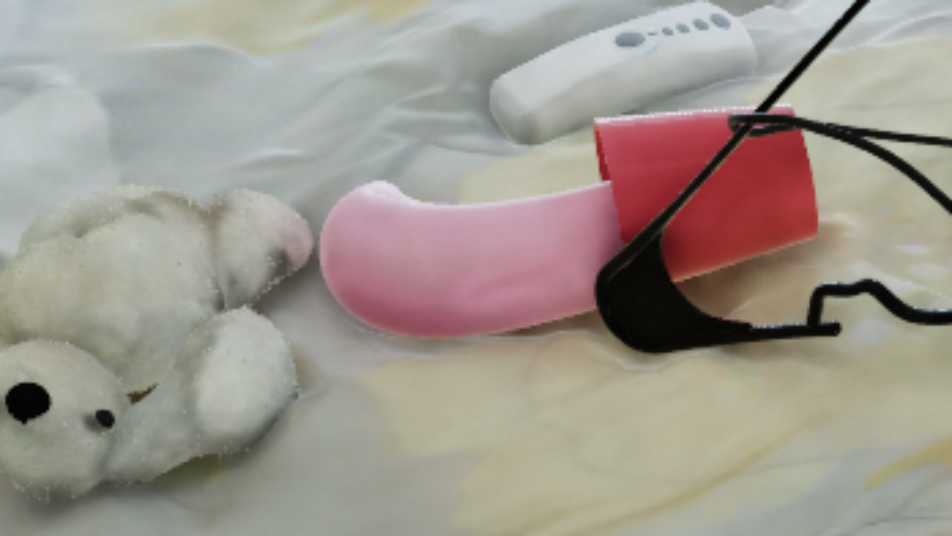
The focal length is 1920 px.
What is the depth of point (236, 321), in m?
0.74
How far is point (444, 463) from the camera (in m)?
0.69
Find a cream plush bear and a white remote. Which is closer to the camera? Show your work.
Cream plush bear: pixel (165, 272), depth ≈ 75.4 cm
White remote: pixel (649, 53), depth ≈ 97.5 cm
Comparison: 75.4 < 97.5
Closer: cream plush bear
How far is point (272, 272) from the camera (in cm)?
81.7
